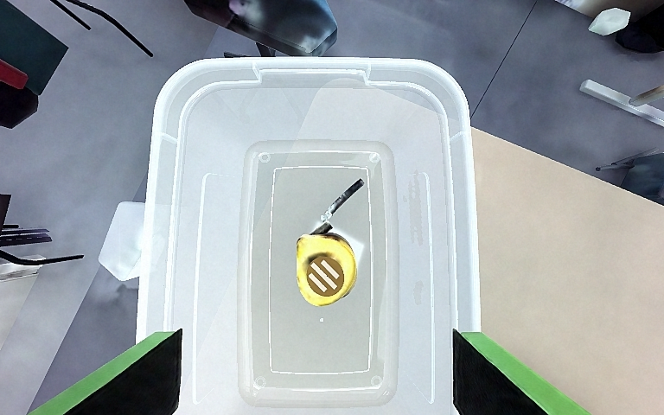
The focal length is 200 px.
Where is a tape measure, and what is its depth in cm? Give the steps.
Location: (318, 287)
Endpoints: (298, 239), (349, 243)
Span in pixels = sqrt((349 - 298)^2 + (243 - 239)^2) = 51 px
Physical span ≈ 5.1 cm
Depth = focal length * physical span / span in pixels = 200 * 5.1 / 51 = 20.0 cm
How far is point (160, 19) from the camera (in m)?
1.183
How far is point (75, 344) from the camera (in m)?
1.086
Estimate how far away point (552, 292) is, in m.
0.238
